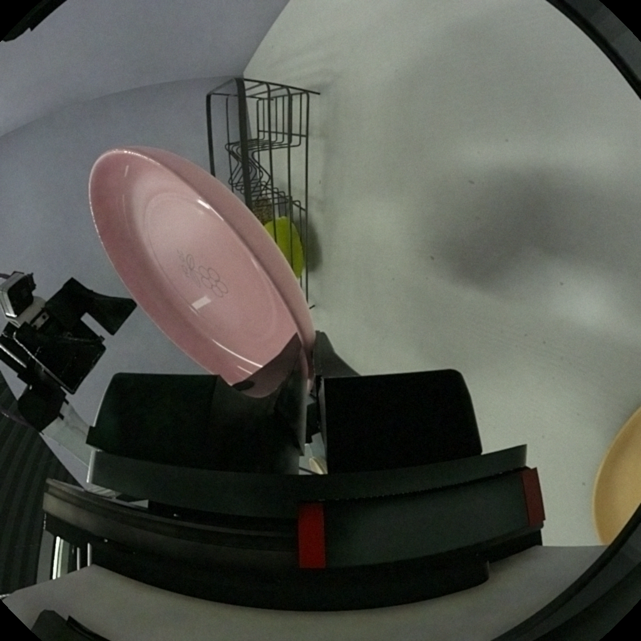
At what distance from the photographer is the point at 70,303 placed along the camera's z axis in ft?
0.93

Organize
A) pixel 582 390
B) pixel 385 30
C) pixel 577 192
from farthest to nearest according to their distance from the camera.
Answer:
pixel 385 30 → pixel 582 390 → pixel 577 192

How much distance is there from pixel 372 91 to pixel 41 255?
73.4 centimetres

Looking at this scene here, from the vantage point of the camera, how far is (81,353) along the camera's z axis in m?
0.23

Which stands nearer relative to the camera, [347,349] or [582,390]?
[582,390]

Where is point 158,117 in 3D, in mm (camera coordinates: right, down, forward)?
(-373, -466, 485)

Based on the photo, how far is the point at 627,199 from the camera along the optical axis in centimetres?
8.7

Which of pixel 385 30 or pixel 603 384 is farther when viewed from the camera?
pixel 385 30

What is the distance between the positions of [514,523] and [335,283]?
0.43 metres

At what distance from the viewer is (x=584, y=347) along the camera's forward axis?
13.9cm

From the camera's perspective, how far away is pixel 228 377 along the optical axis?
0.24 metres

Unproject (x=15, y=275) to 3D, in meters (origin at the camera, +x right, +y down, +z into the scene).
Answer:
(-0.368, -0.055, 0.211)

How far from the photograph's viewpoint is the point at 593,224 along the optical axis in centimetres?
11.4

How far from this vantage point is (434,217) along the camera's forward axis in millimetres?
234

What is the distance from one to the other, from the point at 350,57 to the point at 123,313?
0.40 meters

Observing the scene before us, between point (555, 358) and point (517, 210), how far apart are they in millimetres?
109

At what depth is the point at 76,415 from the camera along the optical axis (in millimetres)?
345
